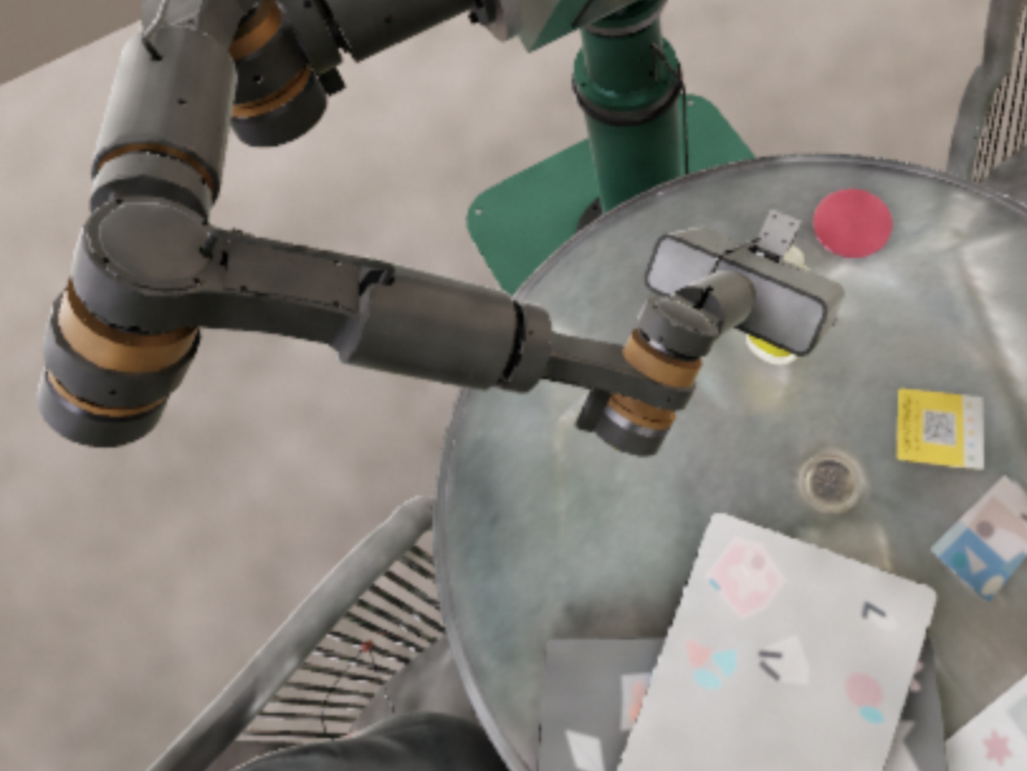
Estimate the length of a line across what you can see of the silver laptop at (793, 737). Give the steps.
Real size: about 20.9 cm
Edges: (650, 685), (885, 770)
Size in pixels = sqrt((885 - 650)^2 + (770 - 685)^2) = 250 px
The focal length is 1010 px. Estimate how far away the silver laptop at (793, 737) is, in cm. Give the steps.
Distance from the camera = focal length * real size / size in pixels = 1010 * 20.9 / 250 = 84.4 cm
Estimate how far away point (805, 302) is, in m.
0.75
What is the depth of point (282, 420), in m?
1.87
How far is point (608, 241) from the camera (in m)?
1.16
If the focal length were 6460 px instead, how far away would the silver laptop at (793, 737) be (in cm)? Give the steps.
Distance from the camera = focal length * real size / size in pixels = 6460 * 20.9 / 250 = 540.1 cm
